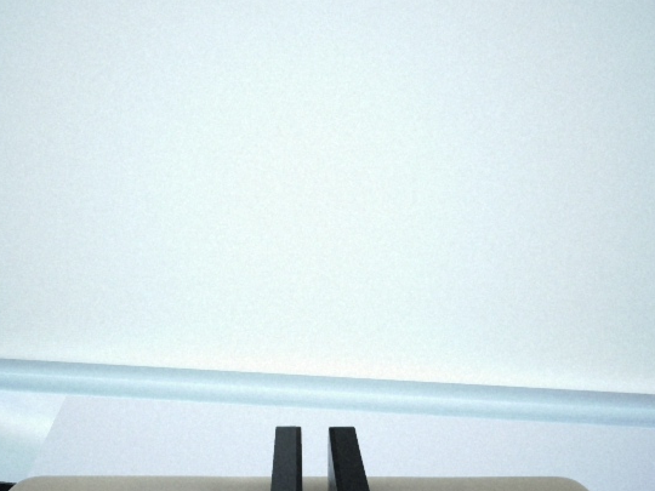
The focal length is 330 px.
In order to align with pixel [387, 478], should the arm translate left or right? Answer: I'm going with right.
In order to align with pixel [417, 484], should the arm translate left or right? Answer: I'm going with right.
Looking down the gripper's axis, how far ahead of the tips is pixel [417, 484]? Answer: Around 0.7 inches to go.
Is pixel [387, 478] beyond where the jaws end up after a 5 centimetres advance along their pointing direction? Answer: no
